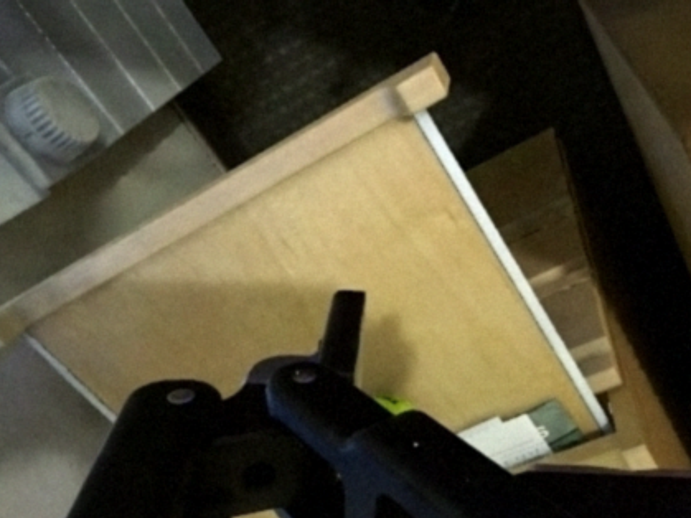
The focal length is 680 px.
* **the document at x=553, y=421 distance from viewpoint (inches):** 20.5
* **the ridged cylinder at x=66, y=127 aperture needed (inches):** 2.6
